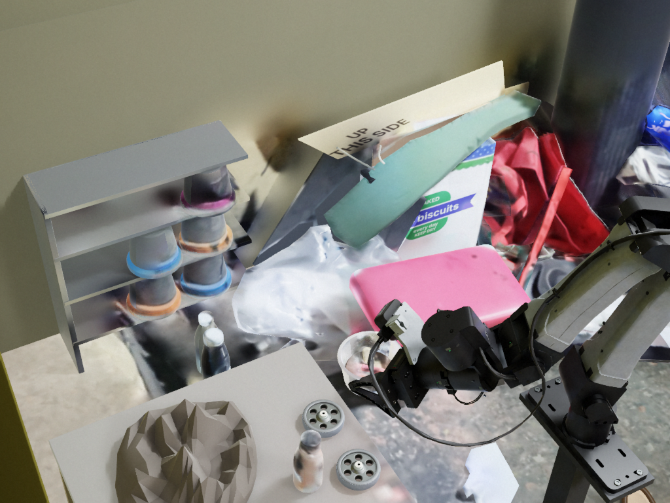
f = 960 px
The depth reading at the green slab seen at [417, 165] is 1.9 metres.
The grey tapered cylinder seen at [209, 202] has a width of 0.1 metres.
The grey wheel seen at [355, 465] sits 1.2 metres from the camera.
